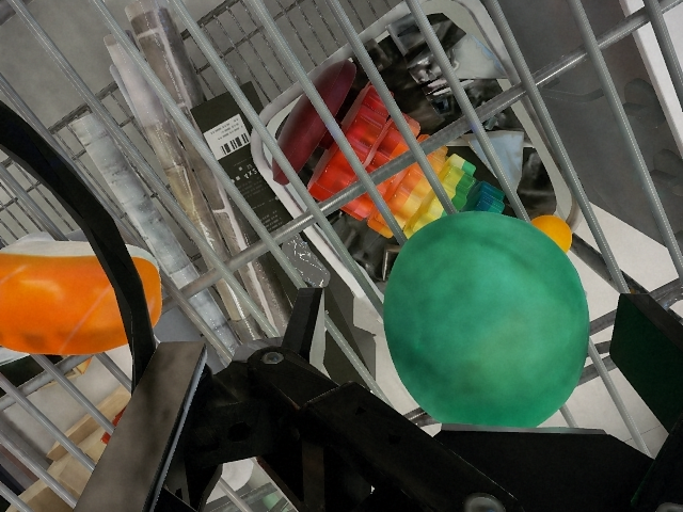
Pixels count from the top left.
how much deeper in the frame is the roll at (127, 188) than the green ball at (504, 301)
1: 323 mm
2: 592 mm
2
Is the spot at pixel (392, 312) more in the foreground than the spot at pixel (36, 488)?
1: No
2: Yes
2
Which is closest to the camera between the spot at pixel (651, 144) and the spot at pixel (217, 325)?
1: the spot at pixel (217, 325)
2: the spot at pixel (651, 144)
2
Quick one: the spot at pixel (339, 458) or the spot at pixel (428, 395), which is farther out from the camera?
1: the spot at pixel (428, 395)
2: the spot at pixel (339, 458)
1
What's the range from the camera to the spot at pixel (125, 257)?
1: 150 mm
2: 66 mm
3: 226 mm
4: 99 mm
4
